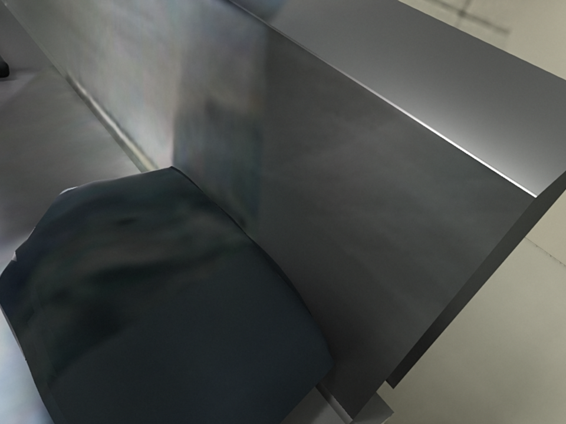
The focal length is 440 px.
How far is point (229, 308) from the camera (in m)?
0.173
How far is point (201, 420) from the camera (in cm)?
14.4
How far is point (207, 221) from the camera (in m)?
0.206
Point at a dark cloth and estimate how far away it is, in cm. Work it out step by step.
Position in the image: (101, 302)
Opposite edges: (30, 371), (273, 260)
Size in the image = √((273 - 30)² + (371 - 260)²) = 267 px
Real size ≈ 10.2 cm
Depth = focal length · real size / size in the image = 440 · 10.2 / 267 = 16.8 cm
